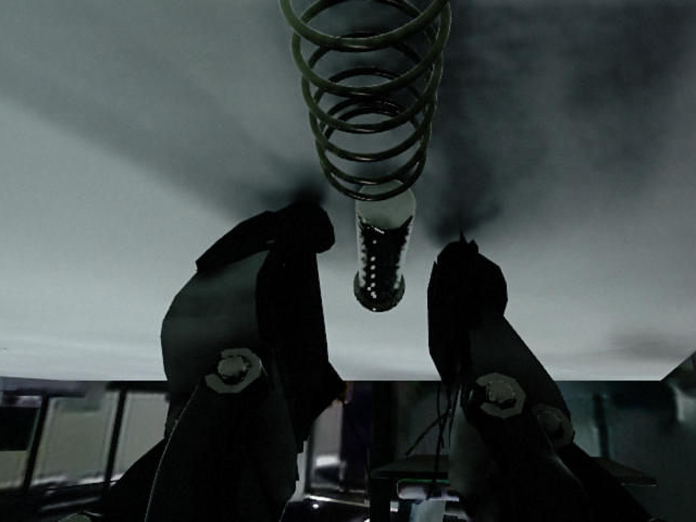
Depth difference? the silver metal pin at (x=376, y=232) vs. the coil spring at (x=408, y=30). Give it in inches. Approximately 2.1 inches.
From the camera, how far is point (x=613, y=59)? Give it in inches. Approximately 2.4 inches.
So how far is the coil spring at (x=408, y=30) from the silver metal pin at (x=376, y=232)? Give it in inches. Approximately 2.1 inches.
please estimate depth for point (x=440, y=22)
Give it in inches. Approximately 1.8 inches.
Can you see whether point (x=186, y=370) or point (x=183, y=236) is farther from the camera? Point (x=183, y=236).
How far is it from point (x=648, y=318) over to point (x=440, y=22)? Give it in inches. Approximately 8.7 inches.
